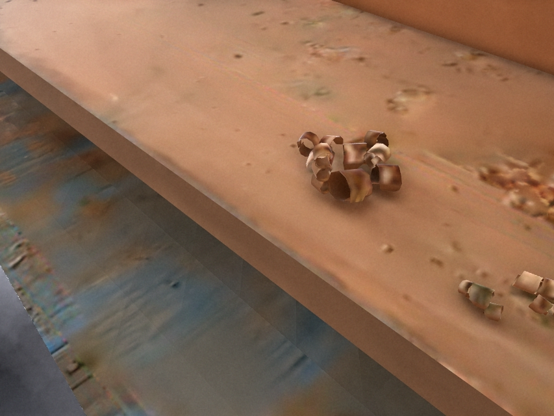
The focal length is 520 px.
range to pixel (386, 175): 8.7 in
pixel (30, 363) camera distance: 7.9 in
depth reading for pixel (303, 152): 9.4 in
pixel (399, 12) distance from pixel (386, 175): 7.3 in
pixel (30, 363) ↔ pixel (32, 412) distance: 0.8 in
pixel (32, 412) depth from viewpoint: 7.3 in
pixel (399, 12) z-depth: 14.1 in
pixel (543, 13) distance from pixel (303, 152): 6.6 in
